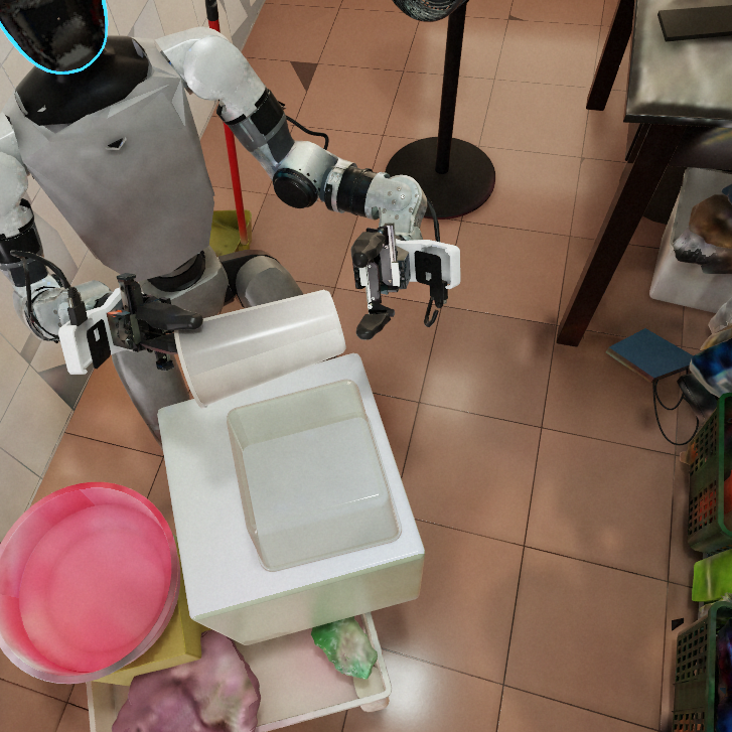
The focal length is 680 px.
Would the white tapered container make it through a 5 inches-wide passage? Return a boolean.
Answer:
True
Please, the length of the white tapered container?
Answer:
6.0 inches.
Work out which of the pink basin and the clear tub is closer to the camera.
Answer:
The clear tub.
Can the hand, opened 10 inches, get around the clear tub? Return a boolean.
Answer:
True
